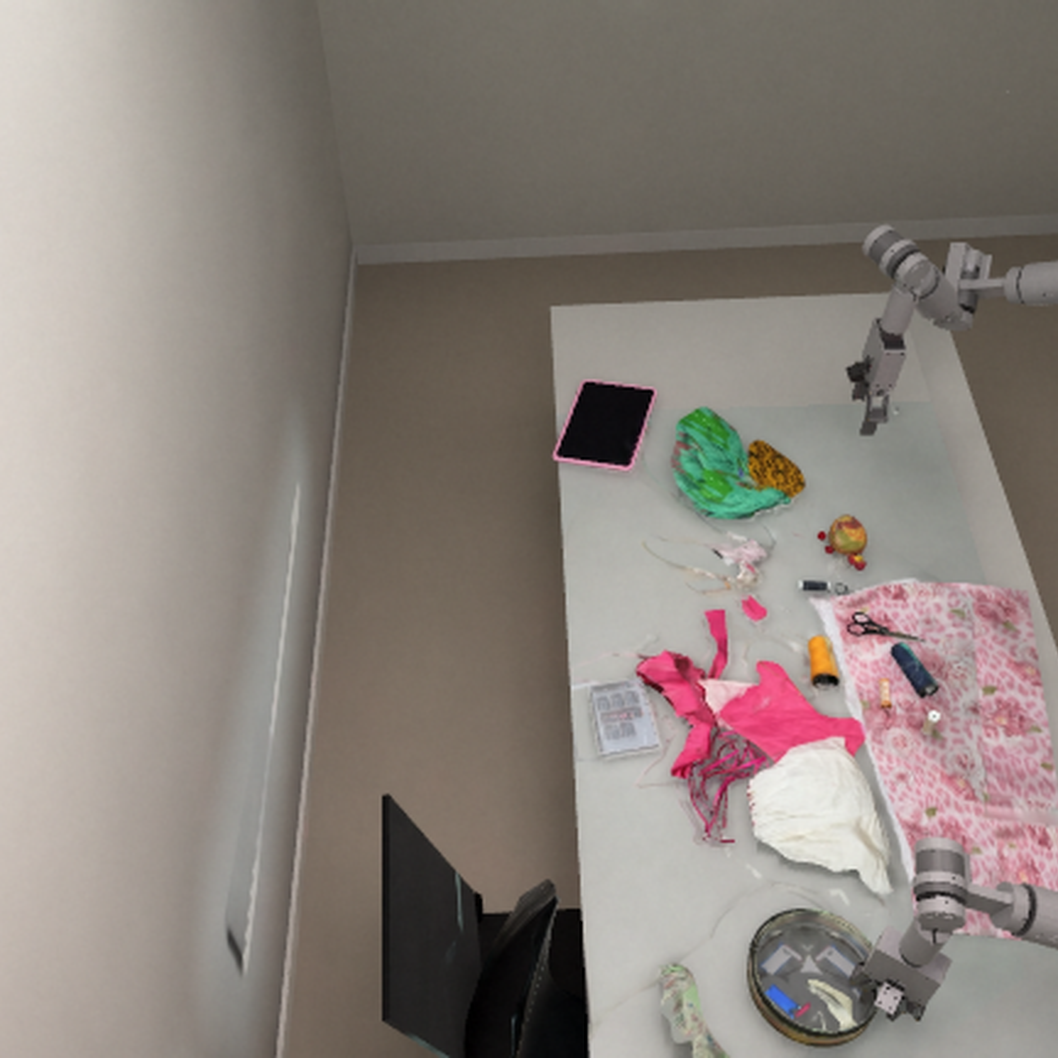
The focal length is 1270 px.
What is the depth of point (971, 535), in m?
2.495
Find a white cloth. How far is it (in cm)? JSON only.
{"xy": [799, 799], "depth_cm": 213.7}
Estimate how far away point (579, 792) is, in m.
2.230
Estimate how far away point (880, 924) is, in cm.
203.9
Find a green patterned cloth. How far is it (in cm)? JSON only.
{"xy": [709, 483], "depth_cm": 257.8}
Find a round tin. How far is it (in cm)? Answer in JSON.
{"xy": [833, 949], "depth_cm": 200.3}
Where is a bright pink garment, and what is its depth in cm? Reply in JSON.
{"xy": [723, 706], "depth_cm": 229.5}
